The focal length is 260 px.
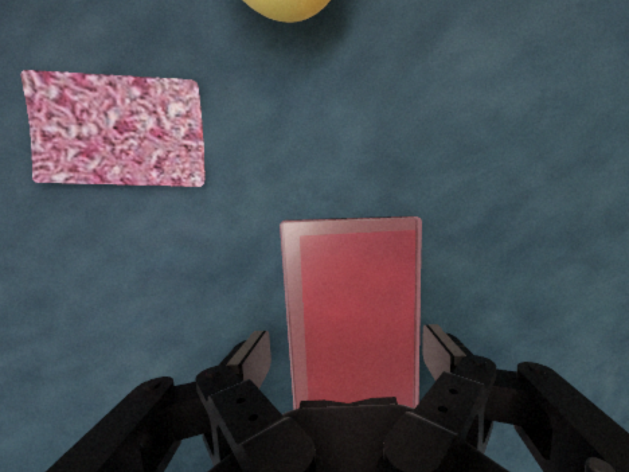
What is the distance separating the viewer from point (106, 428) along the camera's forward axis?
3.03 inches

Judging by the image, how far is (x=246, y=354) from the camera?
4.50 inches

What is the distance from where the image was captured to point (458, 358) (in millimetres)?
93

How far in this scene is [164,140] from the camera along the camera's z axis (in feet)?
0.53

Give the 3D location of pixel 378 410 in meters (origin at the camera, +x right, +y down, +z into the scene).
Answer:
(0.021, 0.052, 0.070)

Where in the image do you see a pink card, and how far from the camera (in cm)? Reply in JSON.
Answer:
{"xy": [122, 144], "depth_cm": 16.3}

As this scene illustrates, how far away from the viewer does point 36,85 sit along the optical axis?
16.4 centimetres

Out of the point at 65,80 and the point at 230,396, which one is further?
the point at 65,80

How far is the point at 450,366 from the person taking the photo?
9.4cm

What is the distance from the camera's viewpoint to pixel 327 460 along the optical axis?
0.06 metres

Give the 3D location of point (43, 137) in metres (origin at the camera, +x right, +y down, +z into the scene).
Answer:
(-0.135, -0.048, 0.165)

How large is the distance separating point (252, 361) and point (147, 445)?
0.04 metres

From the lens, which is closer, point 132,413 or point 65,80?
point 132,413

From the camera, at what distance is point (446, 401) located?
0.06 metres

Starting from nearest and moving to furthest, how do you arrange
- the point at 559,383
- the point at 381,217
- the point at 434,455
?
1. the point at 434,455
2. the point at 559,383
3. the point at 381,217

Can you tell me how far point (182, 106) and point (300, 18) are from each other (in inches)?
3.01

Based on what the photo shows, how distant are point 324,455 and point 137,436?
0.06m

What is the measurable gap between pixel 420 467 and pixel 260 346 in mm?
96
